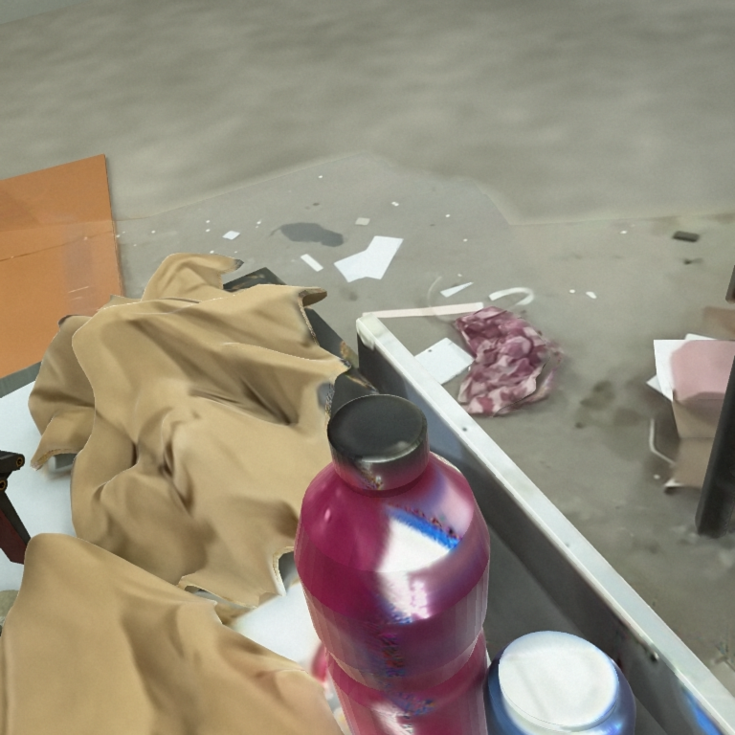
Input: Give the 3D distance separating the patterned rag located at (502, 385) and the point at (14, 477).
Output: 46.4 inches
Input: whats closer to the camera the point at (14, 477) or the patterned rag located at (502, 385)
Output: the point at (14, 477)
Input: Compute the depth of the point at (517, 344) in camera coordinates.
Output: 69.4 inches
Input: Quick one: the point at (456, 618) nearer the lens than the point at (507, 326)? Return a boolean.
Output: true
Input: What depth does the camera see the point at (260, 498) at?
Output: 22.5 inches
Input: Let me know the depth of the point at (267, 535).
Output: 22.2 inches
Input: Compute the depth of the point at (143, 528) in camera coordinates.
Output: 23.1 inches
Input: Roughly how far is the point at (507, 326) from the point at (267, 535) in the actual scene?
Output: 51.3 inches
